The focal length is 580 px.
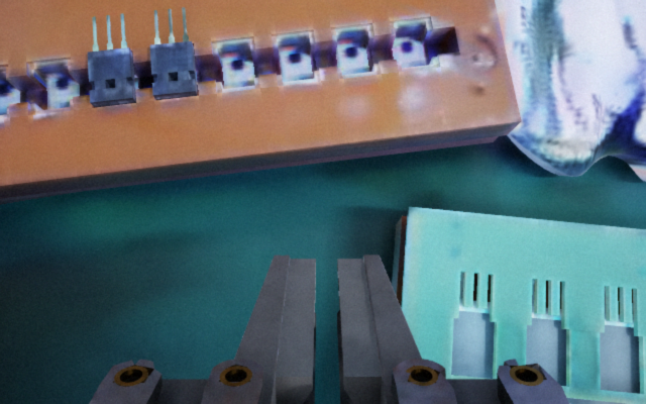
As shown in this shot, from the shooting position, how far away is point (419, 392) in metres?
0.10

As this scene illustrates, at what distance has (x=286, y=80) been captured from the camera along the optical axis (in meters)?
0.24

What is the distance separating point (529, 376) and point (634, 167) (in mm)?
201

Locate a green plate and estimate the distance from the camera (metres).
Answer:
[474,310], 0.229 metres

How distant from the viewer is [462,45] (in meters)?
0.23

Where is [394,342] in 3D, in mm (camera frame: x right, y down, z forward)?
(15, 31, 126)

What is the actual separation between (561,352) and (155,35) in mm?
200

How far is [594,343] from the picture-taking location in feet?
0.73

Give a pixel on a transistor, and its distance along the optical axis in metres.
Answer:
(180, 58), 0.222 metres

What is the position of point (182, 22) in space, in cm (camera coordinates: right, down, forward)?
(-5.5, -7.0, 22.9)

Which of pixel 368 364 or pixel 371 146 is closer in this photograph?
pixel 368 364

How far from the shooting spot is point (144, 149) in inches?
8.54

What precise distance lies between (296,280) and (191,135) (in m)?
0.09

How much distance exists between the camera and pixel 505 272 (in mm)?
229

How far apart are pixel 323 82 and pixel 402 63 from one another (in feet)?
0.13

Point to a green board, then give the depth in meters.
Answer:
(621,250), 0.232 meters

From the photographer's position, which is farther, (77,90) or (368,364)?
(77,90)

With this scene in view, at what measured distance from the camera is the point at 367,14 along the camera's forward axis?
0.23 meters

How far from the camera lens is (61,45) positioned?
0.738 feet
